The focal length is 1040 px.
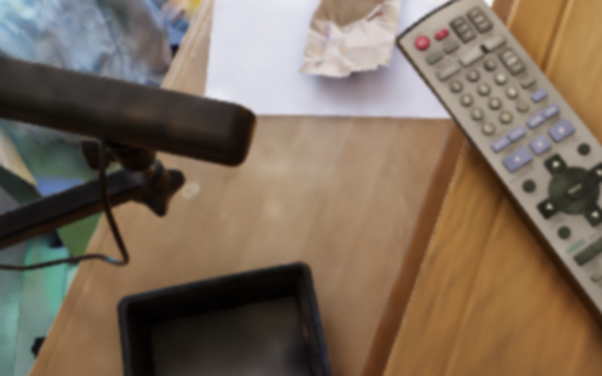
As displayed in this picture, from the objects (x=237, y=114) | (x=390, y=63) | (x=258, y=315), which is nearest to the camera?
(x=237, y=114)

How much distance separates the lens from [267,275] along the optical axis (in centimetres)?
89.0

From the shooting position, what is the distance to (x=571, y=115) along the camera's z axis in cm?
50.0

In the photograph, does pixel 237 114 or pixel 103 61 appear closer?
pixel 237 114

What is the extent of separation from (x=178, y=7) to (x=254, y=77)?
273 mm

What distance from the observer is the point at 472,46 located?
518 millimetres

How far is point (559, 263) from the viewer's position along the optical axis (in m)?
0.483

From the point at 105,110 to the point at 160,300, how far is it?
305 mm

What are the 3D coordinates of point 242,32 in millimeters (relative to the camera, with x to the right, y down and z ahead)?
(-58, -154, 1024)

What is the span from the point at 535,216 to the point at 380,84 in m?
0.520

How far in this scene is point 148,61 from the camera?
110.1cm

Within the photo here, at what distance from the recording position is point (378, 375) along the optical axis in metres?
0.540

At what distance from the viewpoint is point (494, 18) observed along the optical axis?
0.522 meters

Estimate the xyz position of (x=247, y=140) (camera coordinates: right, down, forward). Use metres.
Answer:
(-0.032, -0.029, 0.630)

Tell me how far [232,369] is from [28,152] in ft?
1.044

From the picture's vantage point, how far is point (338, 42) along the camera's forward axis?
39.26 inches

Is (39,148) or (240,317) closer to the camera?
(240,317)
